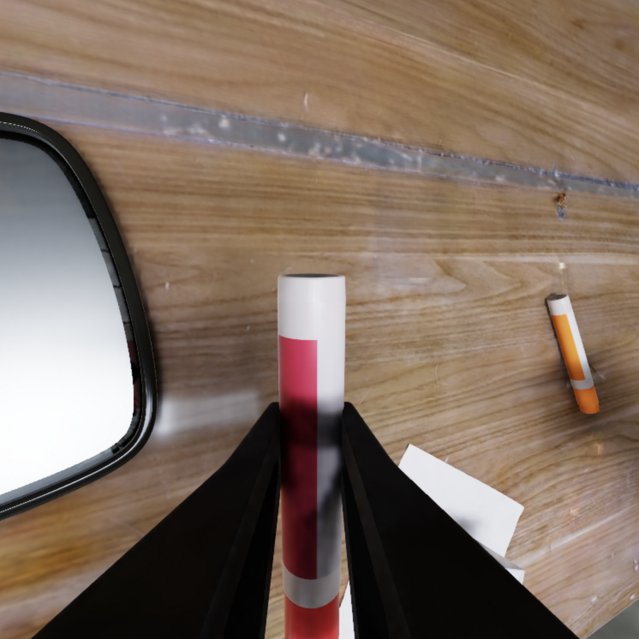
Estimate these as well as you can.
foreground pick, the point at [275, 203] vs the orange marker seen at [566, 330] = The point at [275, 203].
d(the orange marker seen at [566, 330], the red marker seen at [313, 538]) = 34.5 centimetres.
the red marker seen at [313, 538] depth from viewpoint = 9.8 centimetres.
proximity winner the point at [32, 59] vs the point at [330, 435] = The point at [330, 435].
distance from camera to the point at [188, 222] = 21.1 centimetres.
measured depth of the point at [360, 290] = 26.1 centimetres.
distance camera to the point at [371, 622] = 7.5 centimetres.
